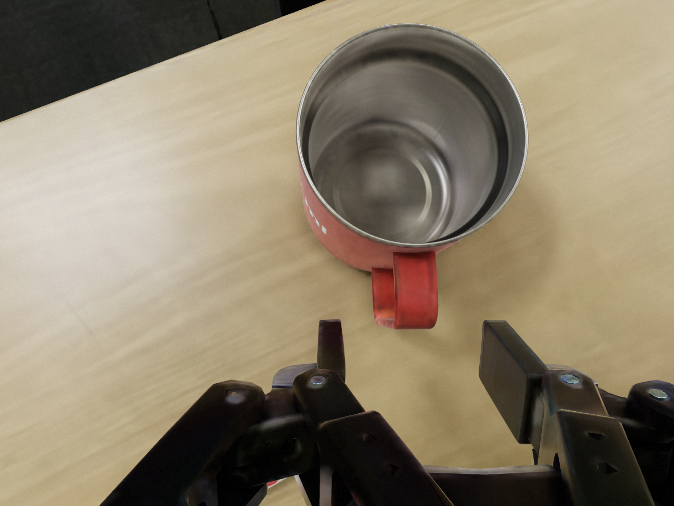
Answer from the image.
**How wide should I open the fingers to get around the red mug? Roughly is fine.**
8 centimeters

